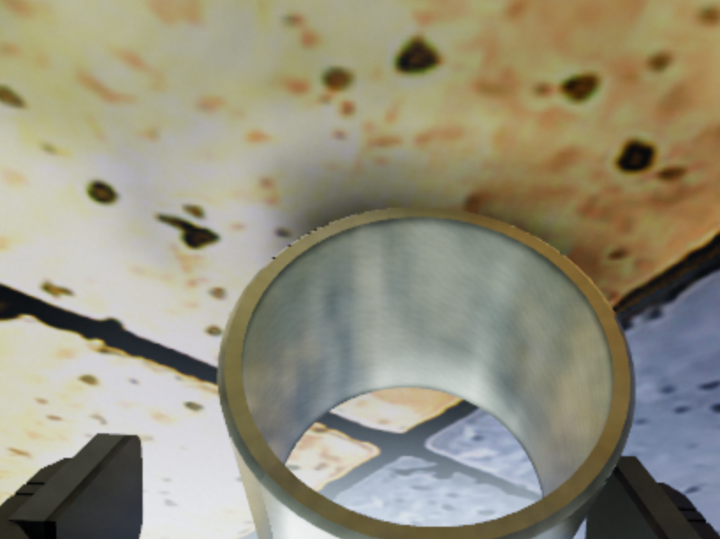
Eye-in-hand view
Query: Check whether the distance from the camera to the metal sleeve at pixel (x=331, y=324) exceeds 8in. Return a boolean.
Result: false
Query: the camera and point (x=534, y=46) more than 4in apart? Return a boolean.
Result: true
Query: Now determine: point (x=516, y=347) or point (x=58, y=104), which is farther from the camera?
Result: point (x=516, y=347)
